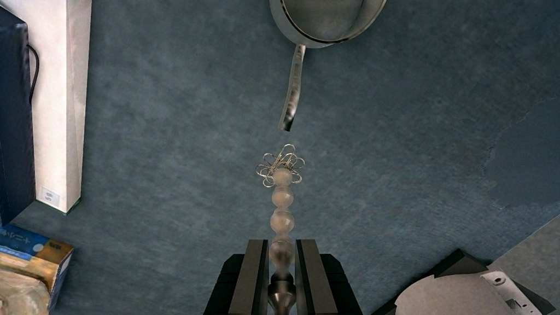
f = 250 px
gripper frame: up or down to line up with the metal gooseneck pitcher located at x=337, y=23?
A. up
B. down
A
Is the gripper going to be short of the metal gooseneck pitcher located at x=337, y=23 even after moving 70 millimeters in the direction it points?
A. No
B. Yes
B
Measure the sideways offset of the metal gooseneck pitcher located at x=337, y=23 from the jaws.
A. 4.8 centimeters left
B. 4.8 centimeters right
B
